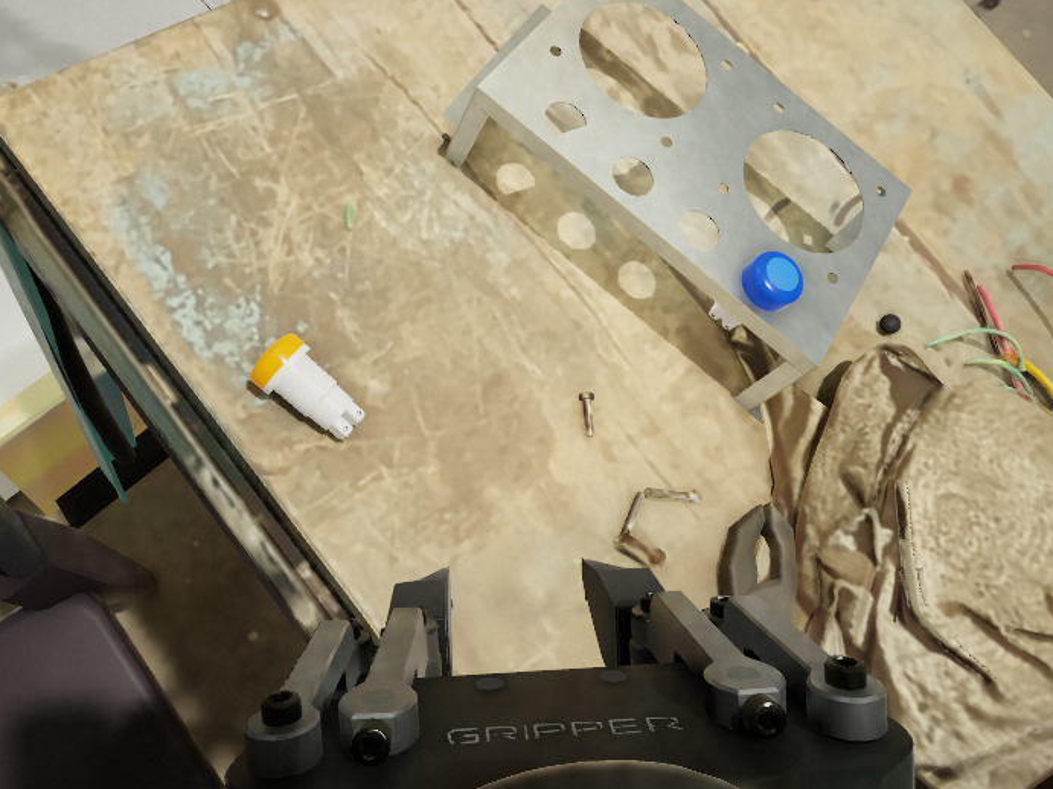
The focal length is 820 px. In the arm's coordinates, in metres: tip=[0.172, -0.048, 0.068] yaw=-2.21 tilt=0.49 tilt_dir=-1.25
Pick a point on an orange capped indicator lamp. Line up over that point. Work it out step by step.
Orange capped indicator lamp: pixel (305, 392)
Going straight down, the gripper lands at: (406, 604)
Gap right in the picture ≈ -0.046 m
Gap up in the picture ≈ 0.087 m
Picture right, in the arm's axes = (cos(yaw), sin(yaw)) = (cos(-2.21), sin(-2.21)) = (-0.597, -0.803)
Picture up, in the arm's axes = (-sin(yaw), cos(yaw)) = (0.803, -0.597)
Move = gap right * picture right + gap up * picture up = -0.046 * (-0.597, -0.803) + 0.087 * (0.803, -0.597) = (0.097, -0.015) m
Target = tip + move = (0.172, -0.048) + (0.097, -0.015) = (0.269, -0.063) m
Length of the move = sqrt(0.097^2 + (-0.015)^2) = 0.098 m
Lined up before moving (within 0.02 m)? 0.098 >= 0.02, so no
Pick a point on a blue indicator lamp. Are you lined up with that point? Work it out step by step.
Blue indicator lamp: pixel (774, 285)
Going straight down, the gripper lands at: (406, 604)
Gap right in the picture ≈ 0.158 m
Gap up in the picture ≈ 0.129 m
Picture right, in the arm's axes = (cos(yaw), sin(yaw)) = (cos(-2.21), sin(-2.21)) = (-0.597, -0.803)
Picture up, in the arm's axes = (-sin(yaw), cos(yaw)) = (0.803, -0.597)
Move = gap right * picture right + gap up * picture up = 0.158 * (-0.597, -0.803) + 0.129 * (0.803, -0.597) = (0.009, -0.204) m
Target = tip + move = (0.172, -0.048) + (0.009, -0.204) = (0.181, -0.252) m
Length of the move = sqrt(0.009^2 + (-0.204)^2) = 0.204 m
Lined up (within 0.02 m)? 0.204 >= 0.02, so no
